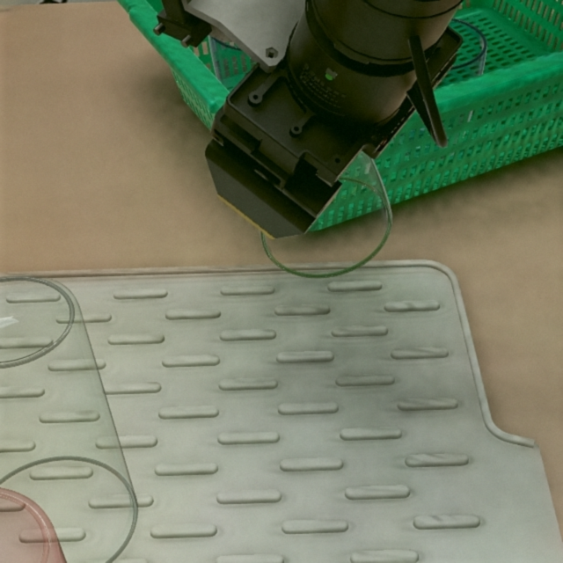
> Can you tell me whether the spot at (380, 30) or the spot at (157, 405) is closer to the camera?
the spot at (380, 30)
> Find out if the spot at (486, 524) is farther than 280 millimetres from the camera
yep
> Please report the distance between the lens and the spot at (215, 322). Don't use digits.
seven hundred forty-one millimetres
